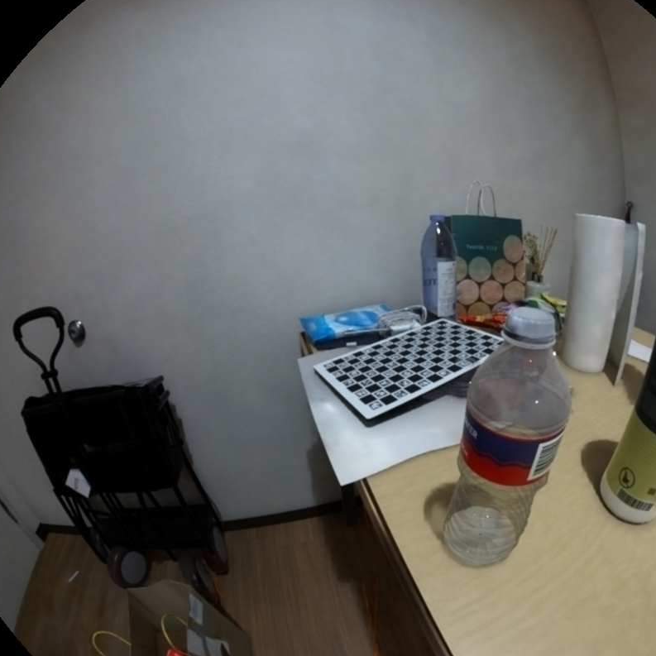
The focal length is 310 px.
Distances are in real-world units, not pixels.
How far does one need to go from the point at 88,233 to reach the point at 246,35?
652mm

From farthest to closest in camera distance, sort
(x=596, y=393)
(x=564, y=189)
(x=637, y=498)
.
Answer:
(x=564, y=189) → (x=596, y=393) → (x=637, y=498)

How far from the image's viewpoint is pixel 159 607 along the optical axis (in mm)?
466

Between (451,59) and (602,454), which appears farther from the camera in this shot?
(451,59)

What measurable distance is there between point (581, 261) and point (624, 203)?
3.960 ft

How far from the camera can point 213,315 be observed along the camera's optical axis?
75.7 centimetres

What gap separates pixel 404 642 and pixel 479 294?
1.010 meters

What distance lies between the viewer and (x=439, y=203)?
773 millimetres

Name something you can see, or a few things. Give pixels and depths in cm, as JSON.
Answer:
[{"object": "white paper towel roll", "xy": [615, 266], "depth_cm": 33.8}, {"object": "brown paper bag", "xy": [202, 655], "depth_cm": 33.1}, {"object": "folding wagon", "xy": [134, 448], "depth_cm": 60.7}, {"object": "clear soda bottle", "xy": [517, 466], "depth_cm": 13.0}, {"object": "clear tall bottle", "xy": [435, 291], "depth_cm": 62.1}]

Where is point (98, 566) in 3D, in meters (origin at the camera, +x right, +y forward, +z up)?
(-0.996, 0.743, -0.932)

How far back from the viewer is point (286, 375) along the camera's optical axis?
0.844 m

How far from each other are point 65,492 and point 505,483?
1097 mm

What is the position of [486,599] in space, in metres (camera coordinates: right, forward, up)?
(0.113, 0.142, -0.202)

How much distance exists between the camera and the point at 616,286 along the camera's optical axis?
349 mm

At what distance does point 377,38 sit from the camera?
58.8 centimetres

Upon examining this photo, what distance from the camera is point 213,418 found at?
0.839 meters

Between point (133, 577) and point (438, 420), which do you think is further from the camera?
point (133, 577)

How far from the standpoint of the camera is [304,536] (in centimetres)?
95.1
